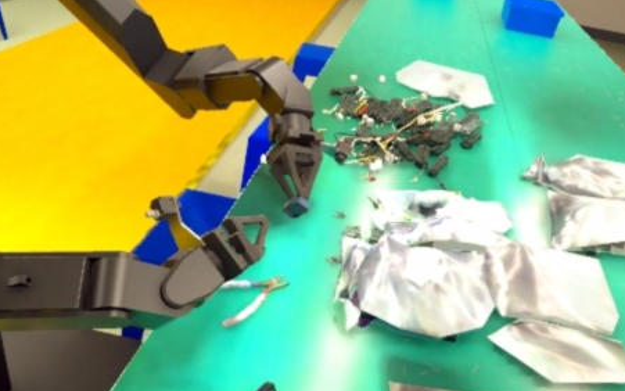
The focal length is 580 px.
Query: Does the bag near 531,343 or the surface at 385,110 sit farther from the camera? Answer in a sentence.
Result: My answer is the surface at 385,110.
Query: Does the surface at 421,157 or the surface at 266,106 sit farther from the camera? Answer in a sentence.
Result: My answer is the surface at 421,157.
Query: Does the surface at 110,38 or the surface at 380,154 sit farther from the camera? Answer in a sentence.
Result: My answer is the surface at 380,154.
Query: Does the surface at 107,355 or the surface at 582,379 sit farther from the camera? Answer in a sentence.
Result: My answer is the surface at 107,355.
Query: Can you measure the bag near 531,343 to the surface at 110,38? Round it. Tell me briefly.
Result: Best guess: 3 feet.
